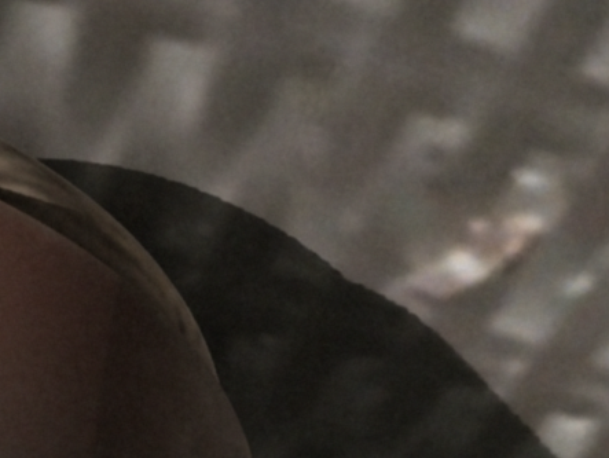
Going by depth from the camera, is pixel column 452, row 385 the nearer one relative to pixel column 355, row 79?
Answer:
Nope.
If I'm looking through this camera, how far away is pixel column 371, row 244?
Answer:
About 15.4 cm.
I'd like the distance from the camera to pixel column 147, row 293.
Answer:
About 11.6 cm.
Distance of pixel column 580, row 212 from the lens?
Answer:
About 14.9 cm.
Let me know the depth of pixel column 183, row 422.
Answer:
About 10.2 cm.
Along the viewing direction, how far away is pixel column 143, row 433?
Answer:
About 9.5 cm.
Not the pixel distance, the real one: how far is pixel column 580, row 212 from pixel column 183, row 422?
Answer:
About 6.9 cm.
